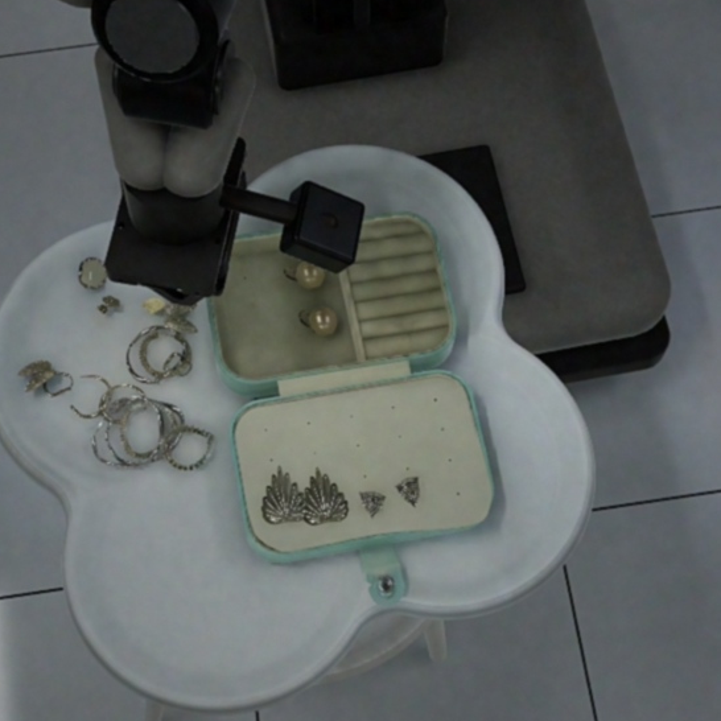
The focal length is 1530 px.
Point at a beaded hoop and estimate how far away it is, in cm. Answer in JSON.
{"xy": [192, 429], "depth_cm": 99.5}
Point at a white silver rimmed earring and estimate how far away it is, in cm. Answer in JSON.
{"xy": [94, 268], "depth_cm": 103.4}
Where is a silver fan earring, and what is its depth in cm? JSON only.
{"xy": [283, 510], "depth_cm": 95.2}
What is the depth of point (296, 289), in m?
1.035
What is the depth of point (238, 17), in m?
1.456
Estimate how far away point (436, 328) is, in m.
1.012
